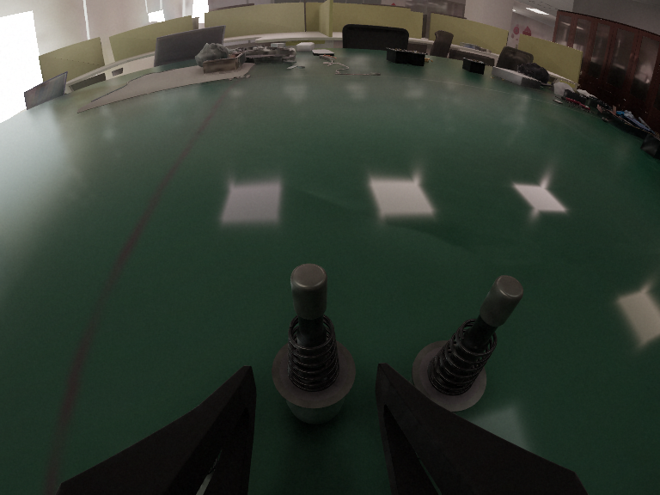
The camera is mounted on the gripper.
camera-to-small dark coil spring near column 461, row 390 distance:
9.4 centimetres
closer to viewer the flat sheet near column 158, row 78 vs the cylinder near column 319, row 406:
the cylinder
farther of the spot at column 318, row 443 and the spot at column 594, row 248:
the spot at column 594, row 248
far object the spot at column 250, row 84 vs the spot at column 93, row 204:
the spot at column 250, row 84
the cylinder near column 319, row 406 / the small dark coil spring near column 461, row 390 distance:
5.0 centimetres
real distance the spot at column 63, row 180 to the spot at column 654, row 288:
68.2 centimetres
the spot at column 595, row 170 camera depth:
35.6 centimetres
